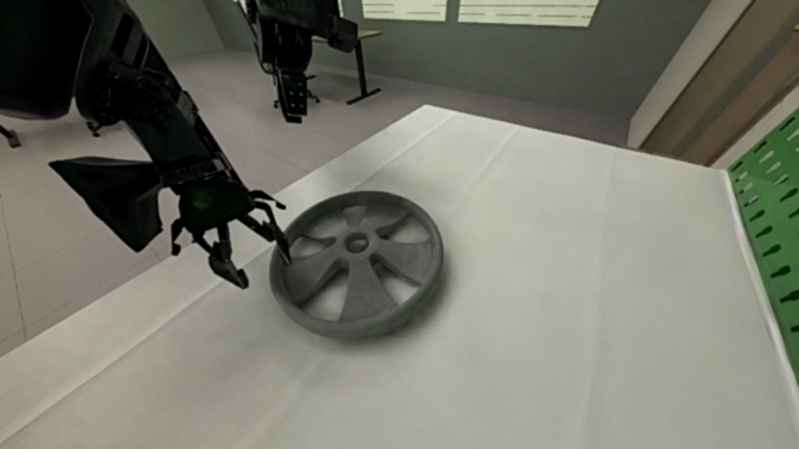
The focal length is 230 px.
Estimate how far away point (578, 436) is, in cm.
25.5
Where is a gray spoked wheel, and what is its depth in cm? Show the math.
Location: (405, 259)
Edges: (269, 265), (442, 265)
Apparent size = 442 − 269 = 173 px
Real size ≈ 27.6 cm
Distance from the camera = focal length × real size ÷ apparent size = 230 × 27.6 ÷ 173 = 36.7 cm
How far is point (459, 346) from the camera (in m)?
0.321
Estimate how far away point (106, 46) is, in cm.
18.8
